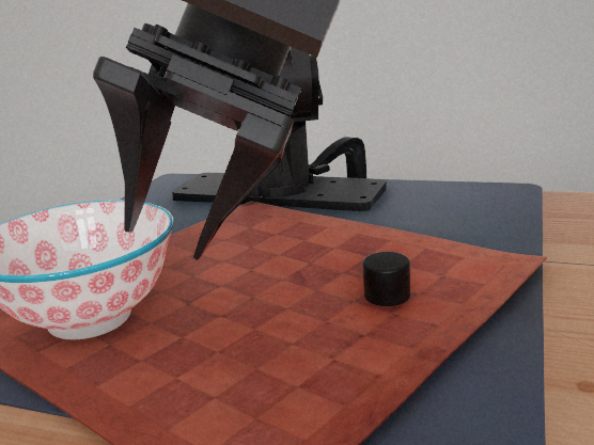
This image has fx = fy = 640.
How far is the black cylinder located at (390, 269) from me, looking through this camera?
(1) 0.8 m
(2) 0.2 m
(3) 0.4 m
(4) 0.1 m
3
Work out how far pixel (506, 67) is from the camera's viewpoint.
(1) 4.3 m
(2) 1.0 m
(3) 2.1 m
3
The white bowl located at (63, 281) and pixel (411, 143): which is further from the camera?
(1) the white bowl located at (63, 281)
(2) pixel (411, 143)
2
Please compute the straight-line distance between pixel (498, 81) and the black cylinder located at (390, 269).
(1) 1.9 m
(2) 0.9 m
(3) 4.1 m
1
distance from pixel (553, 2) to the white bowl located at (63, 281)?
(1) 1.1 m
(2) 0.3 m
(3) 2.1 m
(4) 0.6 m
3
Would pixel (430, 81) be more than 1 m from the camera in this shot?
(1) No
(2) Yes
2
